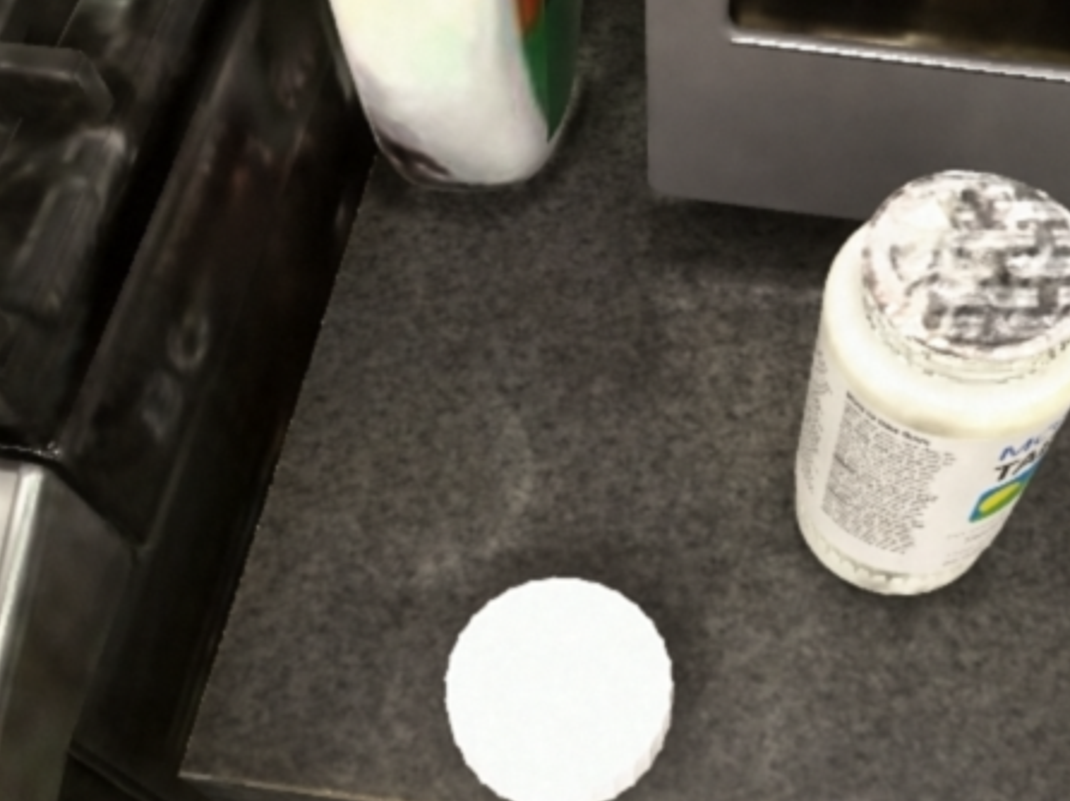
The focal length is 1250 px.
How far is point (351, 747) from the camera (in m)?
0.29
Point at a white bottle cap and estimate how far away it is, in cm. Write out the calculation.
Location: (560, 708)
Endpoints: (446, 695), (674, 695)
Apparent size = 674 − 446 = 228 px
True size ≈ 5.0 cm
Depth = focal length × true size / apparent size = 1250 × 5.0 / 228 = 27.4 cm
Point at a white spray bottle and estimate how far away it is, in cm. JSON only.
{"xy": [430, 27], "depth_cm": 29.5}
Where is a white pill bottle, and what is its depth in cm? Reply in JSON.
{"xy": [953, 334], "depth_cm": 21.8}
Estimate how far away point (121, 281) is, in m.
0.26
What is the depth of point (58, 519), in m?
0.24
